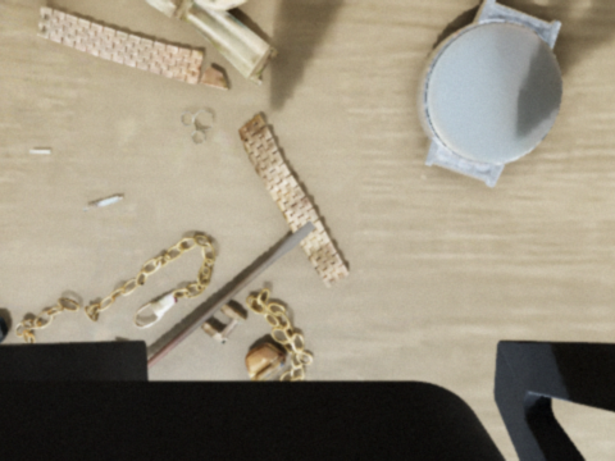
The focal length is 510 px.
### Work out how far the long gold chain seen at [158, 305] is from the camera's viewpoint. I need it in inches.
About 7.4 inches.

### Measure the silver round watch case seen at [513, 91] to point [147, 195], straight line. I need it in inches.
About 5.1 inches.

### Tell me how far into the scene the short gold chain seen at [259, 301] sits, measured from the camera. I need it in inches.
About 7.4 inches.

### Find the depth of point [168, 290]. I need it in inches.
About 7.4 inches.

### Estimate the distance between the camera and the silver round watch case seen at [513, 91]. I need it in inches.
About 6.6 inches.

